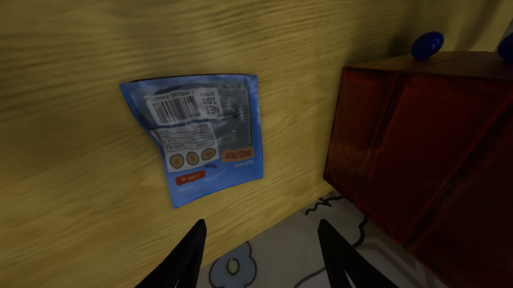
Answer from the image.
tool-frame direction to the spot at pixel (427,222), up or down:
Down
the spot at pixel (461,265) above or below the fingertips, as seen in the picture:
Below
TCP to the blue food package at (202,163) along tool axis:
8.7 centimetres
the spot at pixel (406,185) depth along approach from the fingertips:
6.9 centimetres
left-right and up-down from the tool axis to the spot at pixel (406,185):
Right by 17.3 centimetres, down by 3.0 centimetres
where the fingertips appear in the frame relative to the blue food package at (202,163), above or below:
Below
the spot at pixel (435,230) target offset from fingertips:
Right by 19.1 centimetres, down by 6.3 centimetres, forward by 3.5 centimetres
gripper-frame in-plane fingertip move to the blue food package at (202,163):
Left by 7.0 centimetres, down by 1.1 centimetres
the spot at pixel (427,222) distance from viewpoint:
17.5 centimetres
